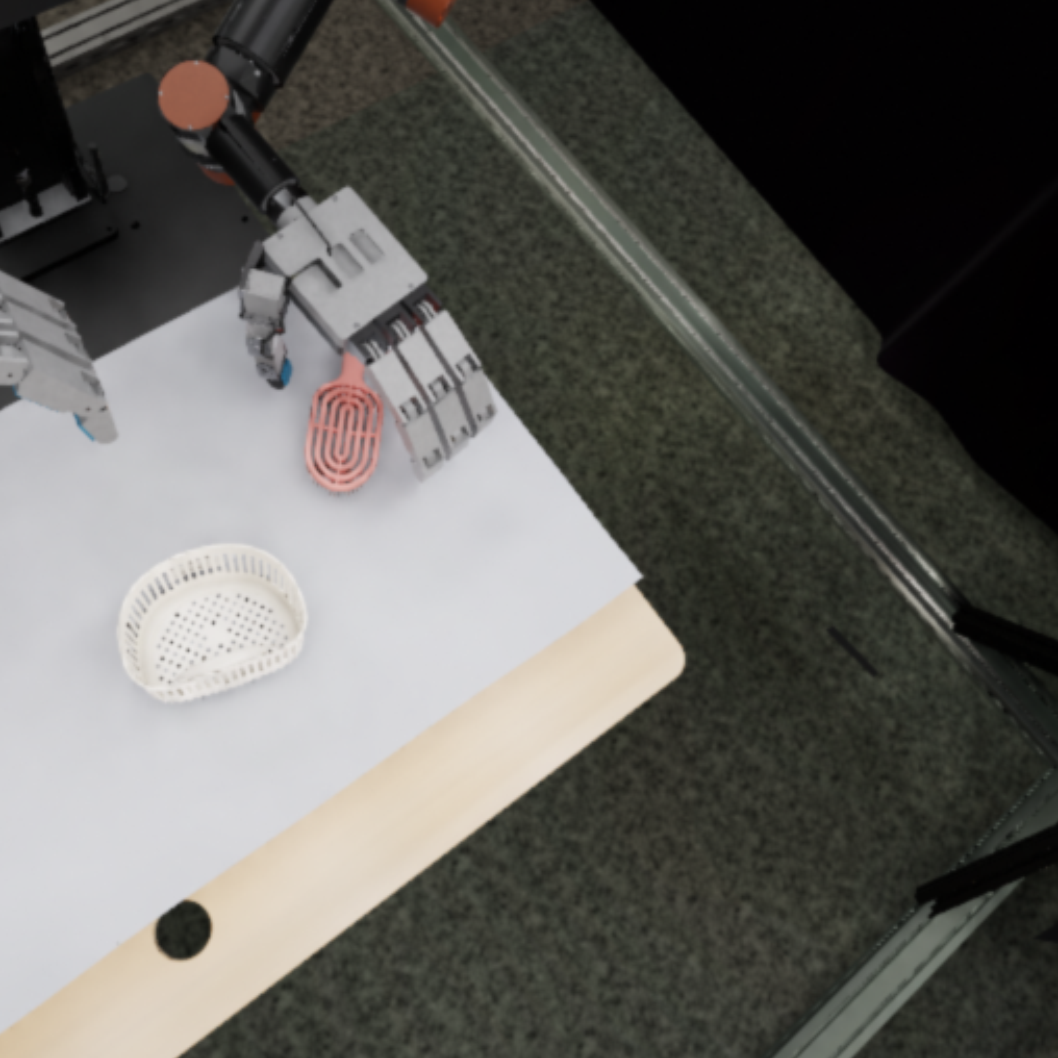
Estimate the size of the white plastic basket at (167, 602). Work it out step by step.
Actual span ≈ 16.0 cm
Opposite edges: (119, 649), (299, 589)
Span in the image = √((299 - 119)² + (649 - 589)²) = 190 px
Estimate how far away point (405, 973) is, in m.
1.600
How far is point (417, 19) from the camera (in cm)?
211.9
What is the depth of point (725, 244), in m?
2.102
